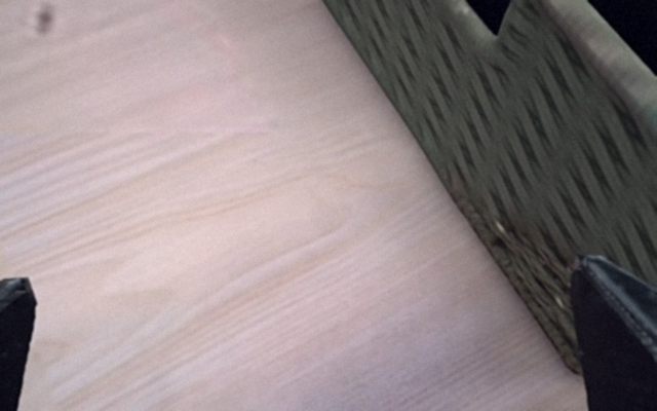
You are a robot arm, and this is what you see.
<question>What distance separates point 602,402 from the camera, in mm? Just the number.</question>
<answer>97</answer>
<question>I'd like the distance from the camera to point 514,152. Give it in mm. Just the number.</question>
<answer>239</answer>
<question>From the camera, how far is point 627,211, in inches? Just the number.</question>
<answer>7.7</answer>
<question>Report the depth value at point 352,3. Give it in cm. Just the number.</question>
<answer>31.0</answer>
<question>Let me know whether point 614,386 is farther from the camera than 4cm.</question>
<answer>yep</answer>
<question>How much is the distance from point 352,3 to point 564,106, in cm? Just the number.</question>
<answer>13.2</answer>
